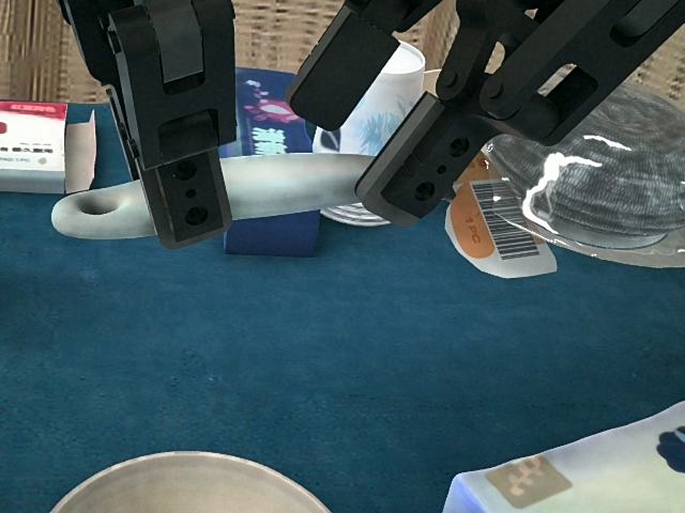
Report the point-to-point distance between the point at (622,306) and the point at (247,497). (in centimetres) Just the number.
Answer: 31.8
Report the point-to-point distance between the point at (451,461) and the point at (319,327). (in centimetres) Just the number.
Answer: 11.4
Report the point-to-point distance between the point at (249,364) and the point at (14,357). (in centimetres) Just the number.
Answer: 11.7
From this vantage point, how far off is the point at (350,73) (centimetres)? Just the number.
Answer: 39.1
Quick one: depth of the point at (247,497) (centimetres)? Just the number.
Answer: 49.0
